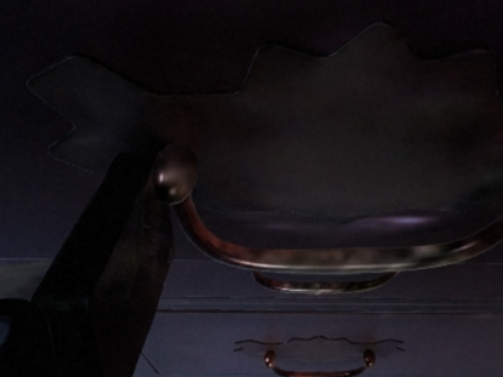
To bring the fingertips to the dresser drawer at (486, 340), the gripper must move 3.4 inches to the right, 8.7 inches down and 7.0 inches forward.
